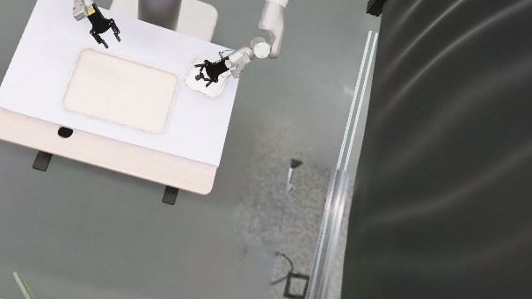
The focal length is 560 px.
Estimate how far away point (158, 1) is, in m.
2.14
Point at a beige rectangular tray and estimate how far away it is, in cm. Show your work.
Location: (144, 100)
Opposite edges: (70, 76), (172, 106)
Apparent size = sqrt((172 - 70)^2 + (106 - 76)^2) = 106 px
Physical size ≈ 37.6 cm
Depth = focal length * physical size / apparent size = 560 * 37.6 / 106 = 198.6 cm
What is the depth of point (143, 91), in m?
2.11
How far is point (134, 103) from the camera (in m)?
2.08
